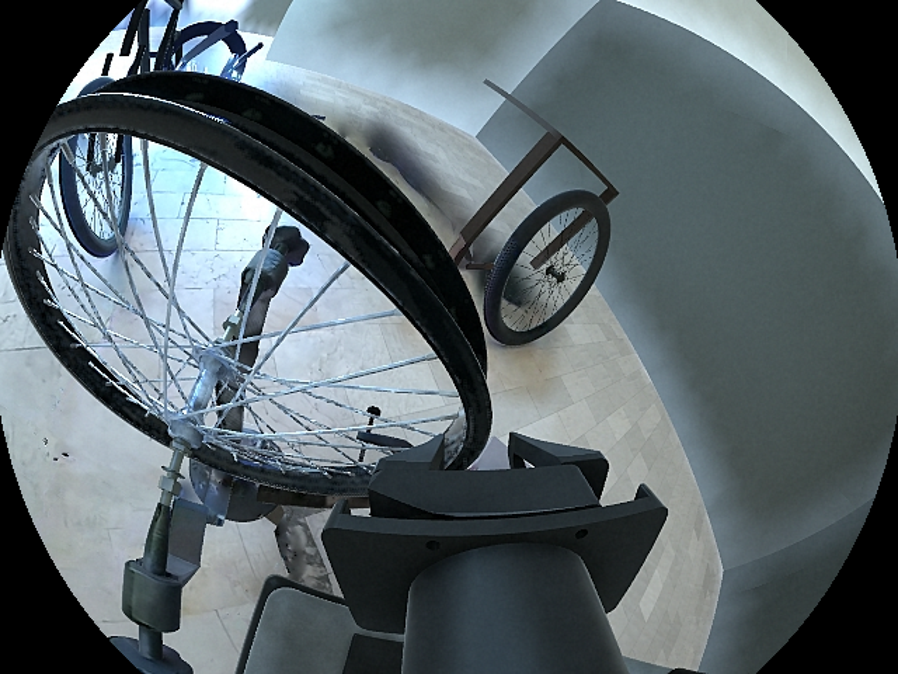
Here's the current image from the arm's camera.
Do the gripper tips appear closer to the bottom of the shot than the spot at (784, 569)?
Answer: No.
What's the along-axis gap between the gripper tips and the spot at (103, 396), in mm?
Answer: Around 14 millimetres forward.
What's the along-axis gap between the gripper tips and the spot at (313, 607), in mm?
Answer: Around 74 millimetres forward.
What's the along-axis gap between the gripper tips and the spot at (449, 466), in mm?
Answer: Around 38 millimetres forward.
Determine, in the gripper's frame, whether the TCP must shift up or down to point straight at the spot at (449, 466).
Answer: It's down.
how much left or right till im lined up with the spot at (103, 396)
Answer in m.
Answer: 0.399 metres to the left or so.
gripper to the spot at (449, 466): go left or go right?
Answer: It's left for the spot at (449, 466).
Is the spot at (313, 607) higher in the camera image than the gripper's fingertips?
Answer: No.
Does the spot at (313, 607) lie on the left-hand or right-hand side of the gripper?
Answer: Pretty sure it's left.
